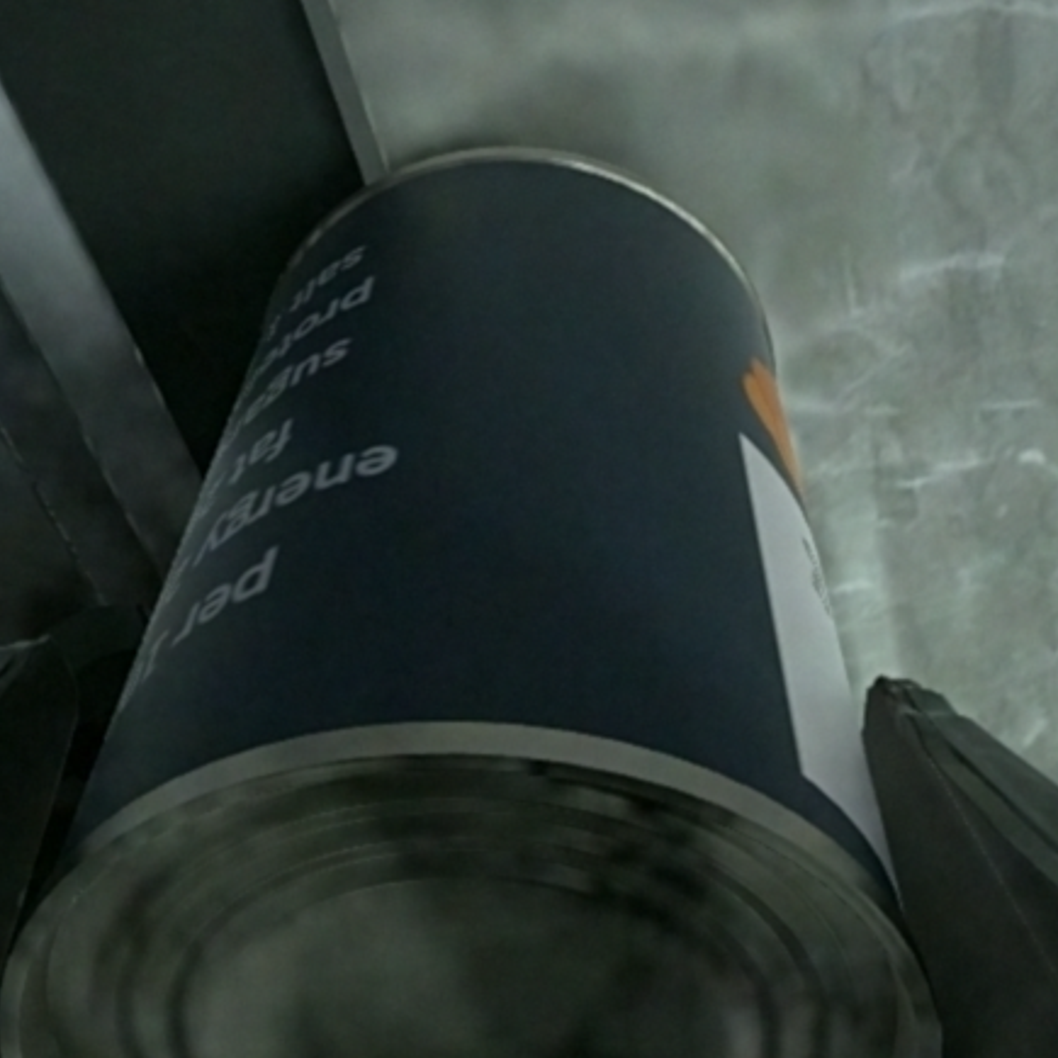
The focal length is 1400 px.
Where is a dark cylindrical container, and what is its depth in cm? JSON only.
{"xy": [519, 767], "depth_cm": 9.2}
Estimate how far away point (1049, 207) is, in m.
0.253
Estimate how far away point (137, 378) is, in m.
0.177
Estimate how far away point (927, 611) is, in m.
0.285
